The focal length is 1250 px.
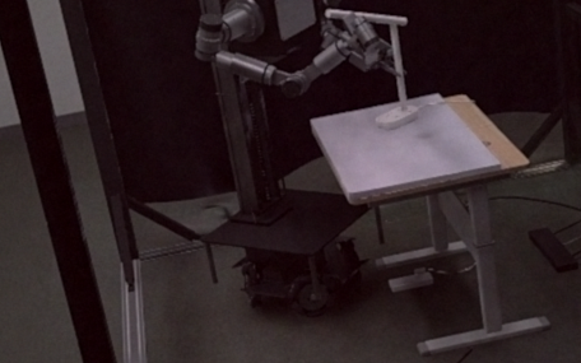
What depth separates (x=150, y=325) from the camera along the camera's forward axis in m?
4.774

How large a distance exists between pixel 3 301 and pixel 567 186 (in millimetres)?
2429

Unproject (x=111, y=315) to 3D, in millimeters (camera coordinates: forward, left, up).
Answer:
(4912, 704, -526)

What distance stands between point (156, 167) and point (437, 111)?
4.395 feet

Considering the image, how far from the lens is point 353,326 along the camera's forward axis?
14.774ft

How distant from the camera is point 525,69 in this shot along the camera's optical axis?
17.645 ft

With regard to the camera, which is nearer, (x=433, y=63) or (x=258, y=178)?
(x=258, y=178)

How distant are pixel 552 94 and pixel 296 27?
1.605 meters

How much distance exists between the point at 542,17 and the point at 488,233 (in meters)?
1.542

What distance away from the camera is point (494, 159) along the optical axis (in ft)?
13.266

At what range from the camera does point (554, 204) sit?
5200 millimetres

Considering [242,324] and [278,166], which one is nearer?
[242,324]

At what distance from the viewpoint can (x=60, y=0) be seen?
16.098 ft

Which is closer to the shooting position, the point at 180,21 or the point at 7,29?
the point at 7,29

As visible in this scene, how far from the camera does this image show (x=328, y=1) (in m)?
4.673

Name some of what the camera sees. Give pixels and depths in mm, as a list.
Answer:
- white desk lamp (395, 119): 4479 mm

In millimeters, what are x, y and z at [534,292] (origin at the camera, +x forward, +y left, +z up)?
(4522, -880, -400)

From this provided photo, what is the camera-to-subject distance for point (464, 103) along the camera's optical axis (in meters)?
4.662
